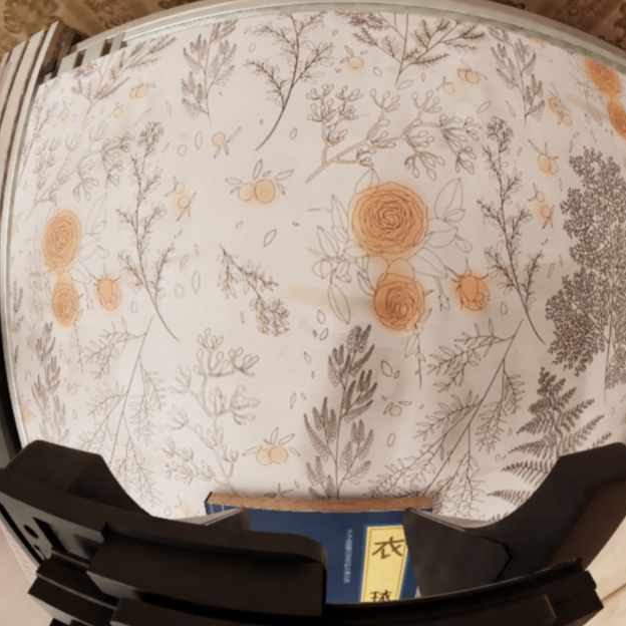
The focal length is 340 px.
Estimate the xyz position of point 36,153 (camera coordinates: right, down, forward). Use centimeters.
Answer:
(-20.6, -11.9, 17.5)

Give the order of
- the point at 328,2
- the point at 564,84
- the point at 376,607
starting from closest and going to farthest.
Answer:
1. the point at 376,607
2. the point at 564,84
3. the point at 328,2

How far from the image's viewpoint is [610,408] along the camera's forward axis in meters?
0.16

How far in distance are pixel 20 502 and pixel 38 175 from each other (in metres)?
0.25

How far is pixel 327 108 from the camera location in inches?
6.35

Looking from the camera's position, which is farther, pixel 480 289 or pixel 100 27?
pixel 100 27

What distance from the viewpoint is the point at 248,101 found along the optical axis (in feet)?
0.54

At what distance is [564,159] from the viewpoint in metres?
0.15

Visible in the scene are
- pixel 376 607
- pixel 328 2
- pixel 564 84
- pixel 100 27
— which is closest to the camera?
pixel 376 607

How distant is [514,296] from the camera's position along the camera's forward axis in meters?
0.16

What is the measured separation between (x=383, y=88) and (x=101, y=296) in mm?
201

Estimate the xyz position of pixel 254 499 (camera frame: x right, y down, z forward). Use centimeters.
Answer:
(-3.4, 10.7, 17.4)

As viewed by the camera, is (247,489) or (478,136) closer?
(478,136)

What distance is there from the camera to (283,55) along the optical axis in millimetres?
160

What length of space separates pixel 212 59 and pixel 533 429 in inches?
11.66

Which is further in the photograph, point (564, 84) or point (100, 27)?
point (100, 27)

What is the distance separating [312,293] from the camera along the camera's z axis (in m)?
0.17

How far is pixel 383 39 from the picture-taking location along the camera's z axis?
0.15 metres

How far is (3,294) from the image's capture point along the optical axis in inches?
7.42

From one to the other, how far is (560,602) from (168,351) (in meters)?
0.19

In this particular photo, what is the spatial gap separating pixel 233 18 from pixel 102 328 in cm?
23.4

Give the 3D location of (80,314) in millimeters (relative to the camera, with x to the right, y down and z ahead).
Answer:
(-145, 0, 179)
